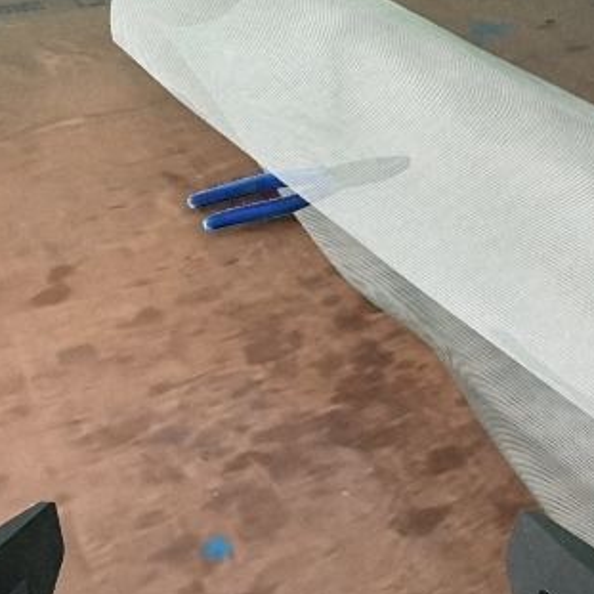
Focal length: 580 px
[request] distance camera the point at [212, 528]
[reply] The camera is 306 mm from the point at [212, 528].
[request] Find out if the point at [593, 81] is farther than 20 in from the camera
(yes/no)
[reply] Yes
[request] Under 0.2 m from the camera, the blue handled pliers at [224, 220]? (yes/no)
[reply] No
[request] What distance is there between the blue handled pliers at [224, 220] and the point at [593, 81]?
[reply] The distance is about 543 mm.
